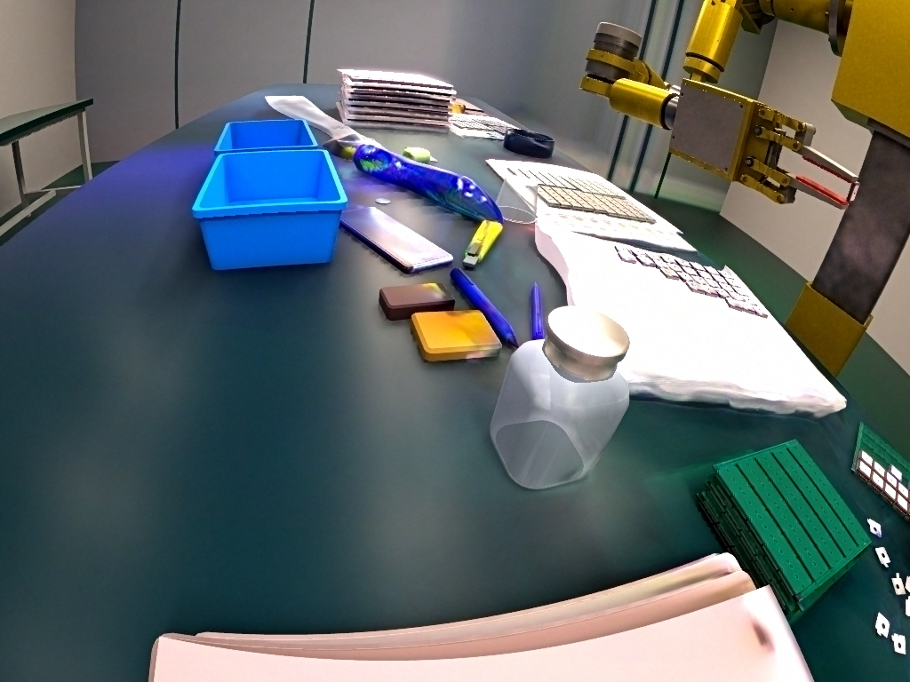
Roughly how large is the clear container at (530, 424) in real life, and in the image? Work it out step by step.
True size ≈ 11.8 cm
Edge pixels: (537, 489), (591, 309)
Apparent size = sqrt((591 - 537)^2 + (489 - 309)^2) = 188 px
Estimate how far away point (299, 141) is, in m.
0.83
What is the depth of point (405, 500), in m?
0.26
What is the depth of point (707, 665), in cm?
14.9
